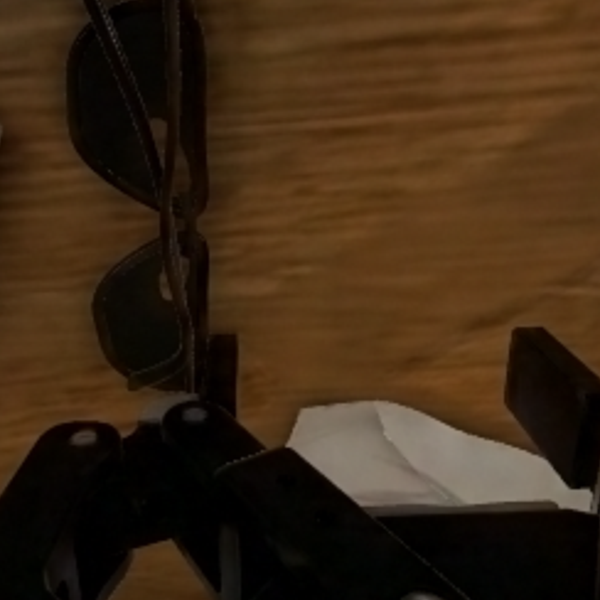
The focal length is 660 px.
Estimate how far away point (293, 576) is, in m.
0.08
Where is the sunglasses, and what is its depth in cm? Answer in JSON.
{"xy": [106, 104], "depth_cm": 18.9}
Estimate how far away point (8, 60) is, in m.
0.18
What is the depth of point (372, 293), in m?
0.23
